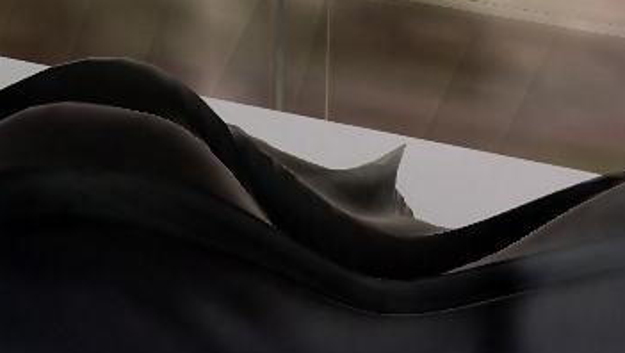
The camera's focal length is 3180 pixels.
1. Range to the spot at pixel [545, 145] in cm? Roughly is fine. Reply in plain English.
Around 66 cm.
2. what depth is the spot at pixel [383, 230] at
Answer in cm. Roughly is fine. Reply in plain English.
Depth: 52 cm.
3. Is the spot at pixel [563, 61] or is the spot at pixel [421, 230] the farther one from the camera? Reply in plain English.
Probably the spot at pixel [563, 61].
